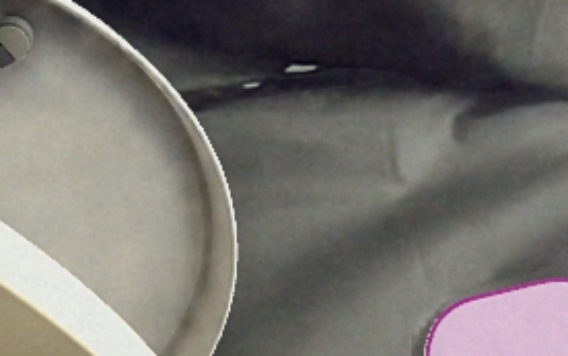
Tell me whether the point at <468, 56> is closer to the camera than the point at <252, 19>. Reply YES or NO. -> NO
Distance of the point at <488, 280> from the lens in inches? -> Depth: 27.0 in.
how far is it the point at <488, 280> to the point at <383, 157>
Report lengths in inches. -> Straight line: 8.4 in.
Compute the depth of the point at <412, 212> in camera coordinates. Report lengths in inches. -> About 29.0 in from the camera.
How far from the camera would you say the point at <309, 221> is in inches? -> Roughly 27.2 in.
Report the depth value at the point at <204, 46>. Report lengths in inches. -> Estimated at 28.0 in.
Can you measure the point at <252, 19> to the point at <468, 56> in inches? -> I get 12.8 in.
